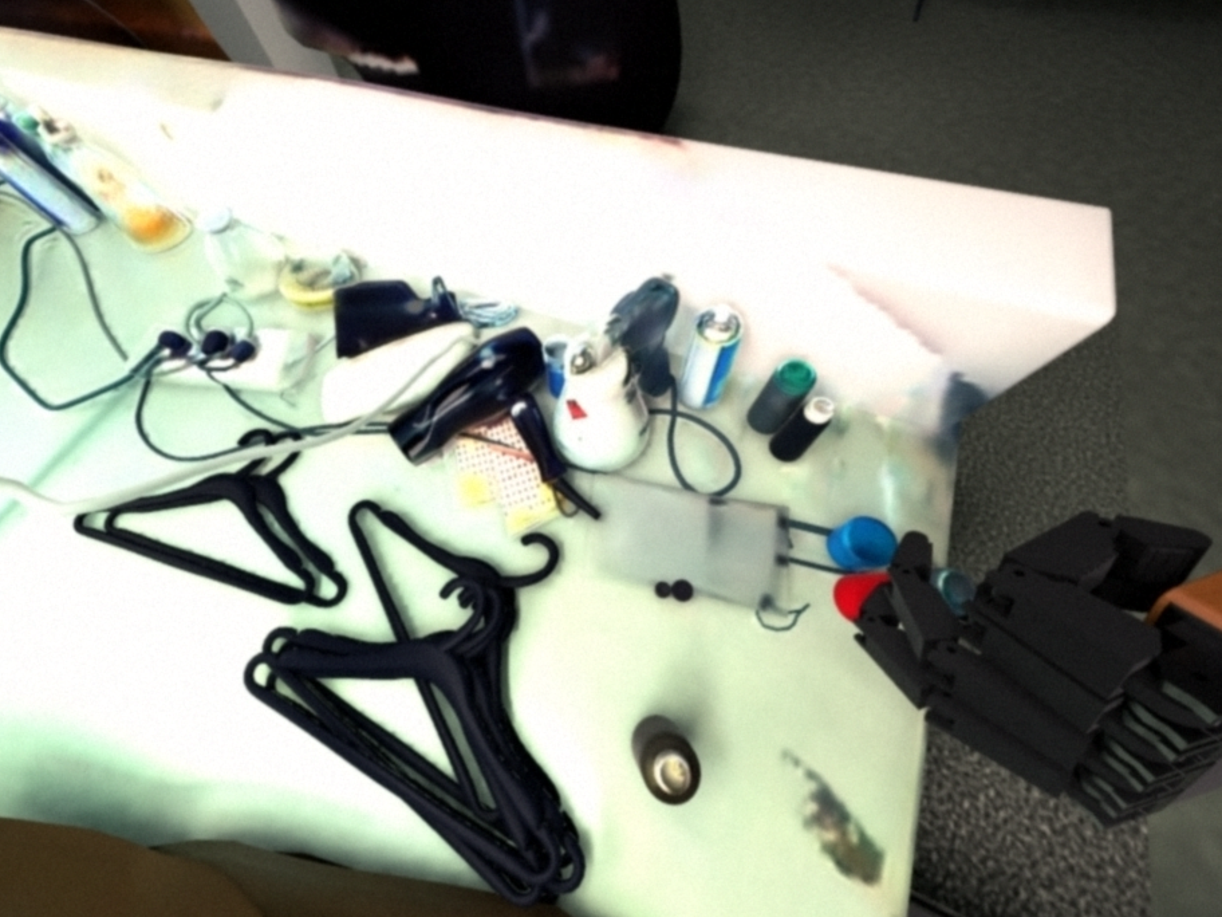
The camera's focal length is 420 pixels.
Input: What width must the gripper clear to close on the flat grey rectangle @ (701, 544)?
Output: 100 millimetres.
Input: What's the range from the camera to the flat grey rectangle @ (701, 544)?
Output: 459 millimetres.
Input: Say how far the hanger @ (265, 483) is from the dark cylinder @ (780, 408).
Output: 643 millimetres.
